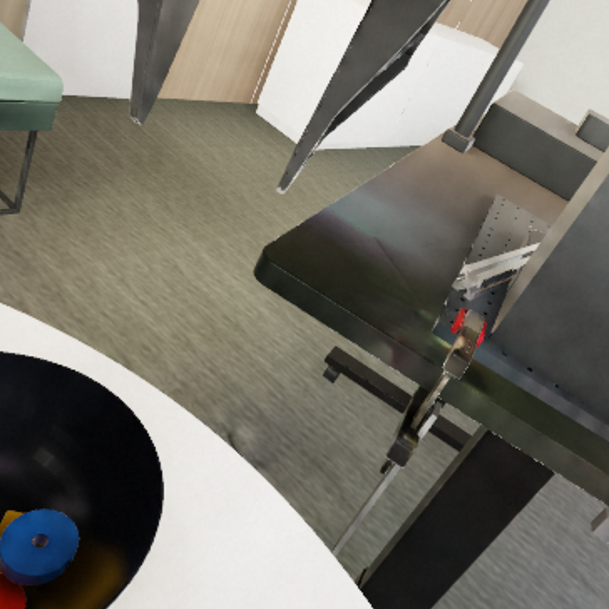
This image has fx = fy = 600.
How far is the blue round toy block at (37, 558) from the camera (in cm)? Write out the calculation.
Real size ≈ 3.6 cm
Endpoints: (37, 510), (37, 585)
Apparent size = 585 - 510 = 75 px
Distance from the camera = focal length · real size / apparent size = 600 · 3.6 / 75 = 28.8 cm
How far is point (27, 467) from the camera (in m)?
0.356
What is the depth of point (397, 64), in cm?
24.5
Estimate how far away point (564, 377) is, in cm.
50.7
